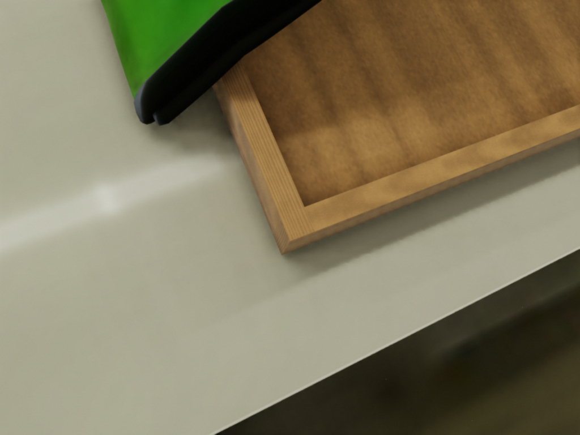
- Need depth of the wooden tray wall near (230, 93) from the camera.
- 4.8 inches
- Distance of pixel (403, 391) from the lens?
- 36.7 inches
- Would pixel (439, 339) be farther from the viewpoint than pixel (12, 136)?
- Yes
